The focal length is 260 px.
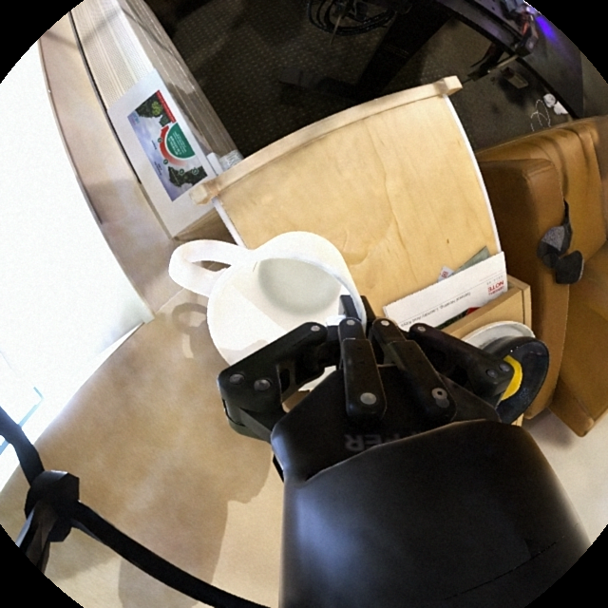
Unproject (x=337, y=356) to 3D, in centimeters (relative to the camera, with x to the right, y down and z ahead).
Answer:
(1.7, 2.6, 12.6)

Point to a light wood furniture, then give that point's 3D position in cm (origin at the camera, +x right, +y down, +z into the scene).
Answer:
(374, 171), at (8.6, -16.1, 27.8)

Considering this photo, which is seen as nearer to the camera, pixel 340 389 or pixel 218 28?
pixel 340 389

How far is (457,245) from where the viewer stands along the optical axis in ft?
1.025

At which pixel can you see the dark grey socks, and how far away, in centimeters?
[561, 235], 28.4 centimeters

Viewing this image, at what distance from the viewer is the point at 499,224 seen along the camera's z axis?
0.403m

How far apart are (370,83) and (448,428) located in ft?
2.870

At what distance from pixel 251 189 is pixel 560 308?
63.2 cm

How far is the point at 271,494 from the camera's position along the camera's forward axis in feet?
1.001

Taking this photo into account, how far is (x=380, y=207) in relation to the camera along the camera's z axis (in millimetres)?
296

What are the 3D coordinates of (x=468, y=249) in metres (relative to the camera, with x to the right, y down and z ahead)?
(0.237, -0.078, 0.314)

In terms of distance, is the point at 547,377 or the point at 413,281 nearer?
the point at 413,281

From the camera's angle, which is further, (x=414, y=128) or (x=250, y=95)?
(x=250, y=95)

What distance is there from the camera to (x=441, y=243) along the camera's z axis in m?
0.312

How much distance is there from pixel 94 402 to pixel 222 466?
0.173 meters

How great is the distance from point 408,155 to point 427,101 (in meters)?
0.089

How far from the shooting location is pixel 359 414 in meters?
0.069

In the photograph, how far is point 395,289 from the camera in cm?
33.8

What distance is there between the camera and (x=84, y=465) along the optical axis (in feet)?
0.383
